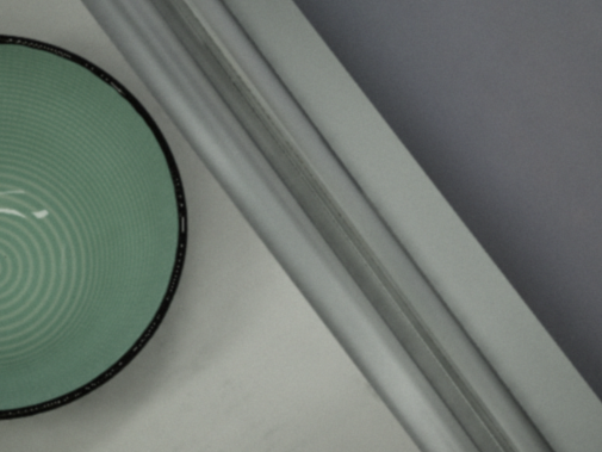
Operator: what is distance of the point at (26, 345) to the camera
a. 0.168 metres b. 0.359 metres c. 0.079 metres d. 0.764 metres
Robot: d.
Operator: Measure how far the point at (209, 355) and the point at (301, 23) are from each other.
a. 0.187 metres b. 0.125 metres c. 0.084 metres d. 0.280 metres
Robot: b.
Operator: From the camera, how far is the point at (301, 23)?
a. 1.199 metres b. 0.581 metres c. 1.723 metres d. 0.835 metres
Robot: d.
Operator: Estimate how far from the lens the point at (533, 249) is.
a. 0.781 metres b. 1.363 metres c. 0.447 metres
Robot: a.
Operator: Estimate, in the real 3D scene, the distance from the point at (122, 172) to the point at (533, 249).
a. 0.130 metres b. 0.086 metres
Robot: a.
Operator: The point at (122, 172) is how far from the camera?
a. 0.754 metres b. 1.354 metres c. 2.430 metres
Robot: a.
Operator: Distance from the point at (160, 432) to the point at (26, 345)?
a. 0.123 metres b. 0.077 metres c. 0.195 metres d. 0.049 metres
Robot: d.
